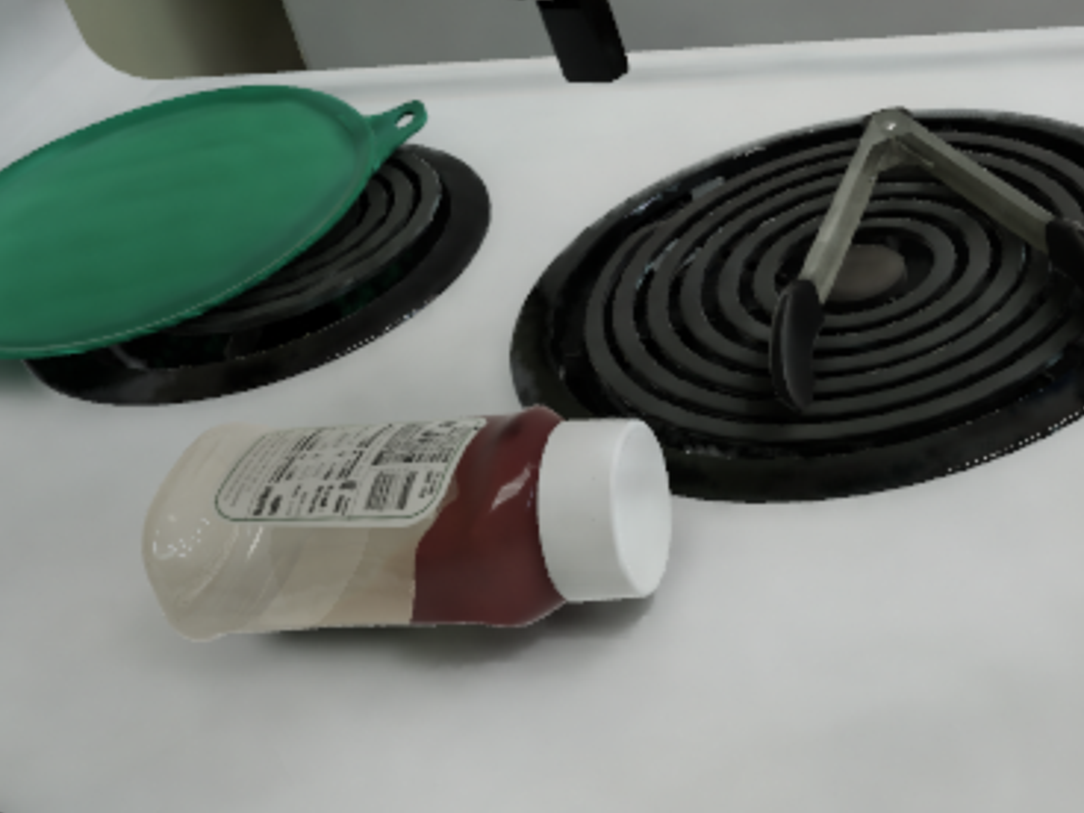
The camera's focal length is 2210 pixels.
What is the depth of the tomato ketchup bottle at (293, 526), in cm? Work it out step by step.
Physical size ≈ 12.0 cm
Opposite edges: (141, 533), (538, 515)
Apparent size = √((538 - 141)² + (533 - 515)²) = 397 px
Depth = focal length · physical size / apparent size = 2210 · 12.0 / 397 = 66.8 cm
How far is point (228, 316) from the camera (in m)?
0.82
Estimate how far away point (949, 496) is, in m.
0.67
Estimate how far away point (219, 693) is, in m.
0.66
